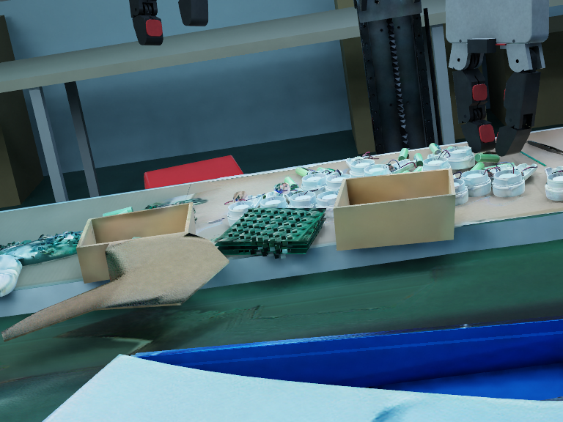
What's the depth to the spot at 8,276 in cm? 140 centimeters
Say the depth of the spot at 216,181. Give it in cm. 178 centimeters
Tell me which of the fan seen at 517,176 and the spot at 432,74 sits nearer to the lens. The fan seen at 517,176
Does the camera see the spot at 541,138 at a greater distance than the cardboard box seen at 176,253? Yep
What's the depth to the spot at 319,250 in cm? 136 centimeters
